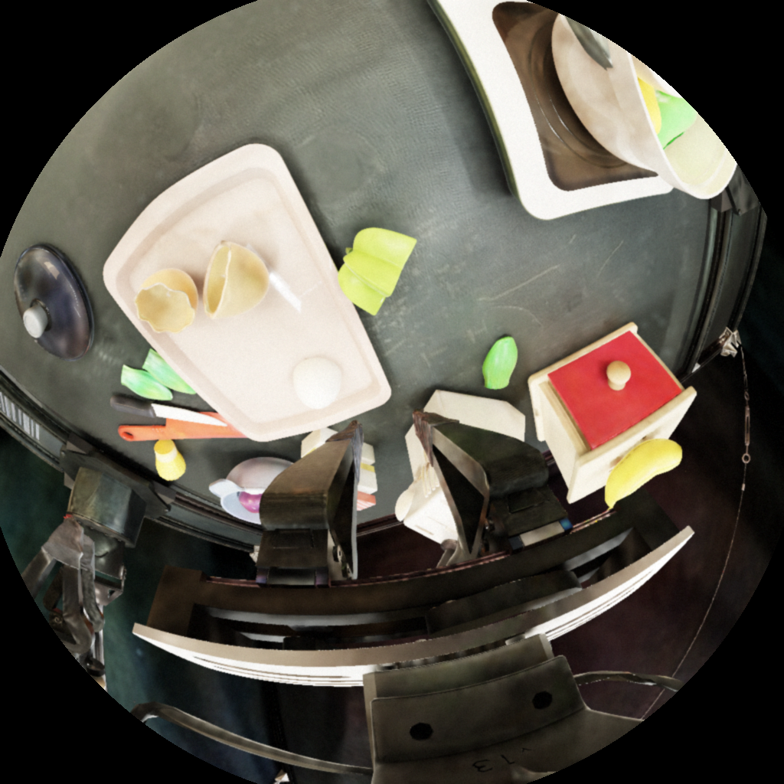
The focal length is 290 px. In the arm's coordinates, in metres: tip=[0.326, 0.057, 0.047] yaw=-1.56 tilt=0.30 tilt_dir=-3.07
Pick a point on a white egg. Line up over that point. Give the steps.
White egg: pixel (313, 375)
Spot straight below the gripper: (371, 330)
Error right in the picture ≈ -0.046 m
Error up in the picture ≈ -0.018 m
Picture right, in the arm's axes = (cos(yaw), sin(yaw)) = (cos(-1.56), sin(-1.56)) = (0.011, -1.000)
Picture up, in the arm's axes = (-sin(yaw), cos(yaw)) = (1.000, 0.011)
Move = error right × picture right + error up × picture up = -0.046 × (0.011, -1.000) + (-0.018) × (1.000, 0.011) = (-0.019, 0.046) m
New position = tip + move = (0.326, 0.057) + (-0.019, 0.046) = (0.307, 0.103) m
Length of the move = √((-0.019)² + 0.046²) = 0.050 m
Already lined up (within 0.02 m)? 0.050 ≥ 0.02, so no
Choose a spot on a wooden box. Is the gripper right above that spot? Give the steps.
Wooden box: pixel (595, 396)
Spot straight below the gripper: (371, 330)
Error right in the picture ≈ 0.192 m
Error up in the picture ≈ -0.052 m
Picture right, in the arm's axes = (cos(yaw), sin(yaw)) = (cos(-1.56), sin(-1.56)) = (0.011, -1.000)
Picture up, in the arm's axes = (-sin(yaw), cos(yaw)) = (1.000, 0.011)
Move = error right × picture right + error up × picture up = 0.192 × (0.011, -1.000) + (-0.052) × (1.000, 0.011) = (-0.050, -0.193) m
New position = tip + move = (0.326, 0.057) + (-0.050, -0.193) = (0.276, -0.136) m
Length of the move = √((-0.050)² + (-0.193)²) = 0.199 m
Lined up (within 0.02 m)? 0.199 ≥ 0.02, so no
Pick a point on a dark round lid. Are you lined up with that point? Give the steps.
Dark round lid: pixel (76, 342)
Spot straight below the gripper: (371, 330)
Error right in the picture ≈ -0.252 m
Error up in the picture ≈ 0.065 m, ignoring height (the point only appears below the landing spot because of the viewpoint)
Picture right, in the arm's axes = (cos(yaw), sin(yaw)) = (cos(-1.56), sin(-1.56)) = (0.011, -1.000)
Picture up, in the arm's axes = (-sin(yaw), cos(yaw)) = (1.000, 0.011)
Move = error right × picture right + error up × picture up = -0.252 × (0.011, -1.000) + 0.065 × (1.000, 0.011) = (0.062, 0.253) m
New position = tip + move = (0.326, 0.057) + (0.062, 0.253) = (0.388, 0.310) m
Length of the move = √(0.062² + 0.253²) = 0.260 m
Lined up (within 0.02 m)? 0.260 ≥ 0.02, so no
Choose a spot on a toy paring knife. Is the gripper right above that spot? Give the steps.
Toy paring knife: pixel (132, 408)
Spot straight below the gripper: (371, 330)
Error right in the picture ≈ -0.244 m
Error up in the picture ≈ -0.023 m
Picture right, in the arm's axes = (cos(yaw), sin(yaw)) = (cos(-1.56), sin(-1.56)) = (0.011, -1.000)
Picture up, in the arm's axes = (-sin(yaw), cos(yaw)) = (1.000, 0.011)
Move = error right × picture right + error up × picture up = -0.244 × (0.011, -1.000) + (-0.023) × (1.000, 0.011) = (-0.026, 0.244) m
New position = tip + move = (0.326, 0.057) + (-0.026, 0.244) = (0.300, 0.301) m
Length of the move = √((-0.026)² + 0.244²) = 0.245 m
Lined up (within 0.02 m)? 0.245 ≥ 0.02, so no
